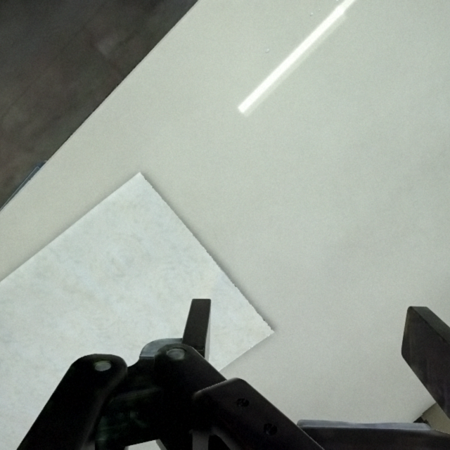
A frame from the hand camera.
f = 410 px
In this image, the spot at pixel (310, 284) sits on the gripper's right.
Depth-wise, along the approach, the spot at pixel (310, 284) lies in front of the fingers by 18.5 centimeters.
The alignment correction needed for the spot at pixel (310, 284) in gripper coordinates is 4.2 centimeters to the right and 6.1 centimeters down.
